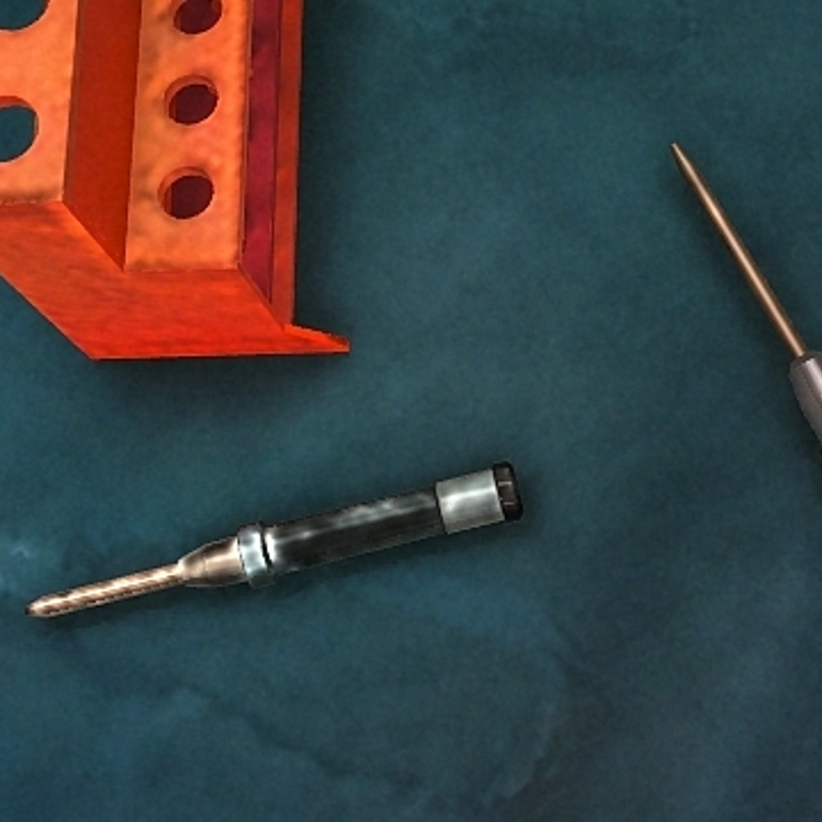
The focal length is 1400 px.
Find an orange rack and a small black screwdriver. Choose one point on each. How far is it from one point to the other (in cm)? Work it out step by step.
Orange rack: at (165, 147), depth ≈ 27.7 cm
Small black screwdriver: at (496, 498), depth ≈ 29.6 cm
Gap across the image ≈ 9.6 cm
Depth gap = 29.6 - 27.7 = 1.9 cm
Straight-line distance = √(gap across the image² + depth gap²) = √(9.6² + 1.9²) = 9.8 cm
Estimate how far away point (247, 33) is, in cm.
28.4
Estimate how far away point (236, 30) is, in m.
0.283
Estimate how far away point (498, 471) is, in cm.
29.7
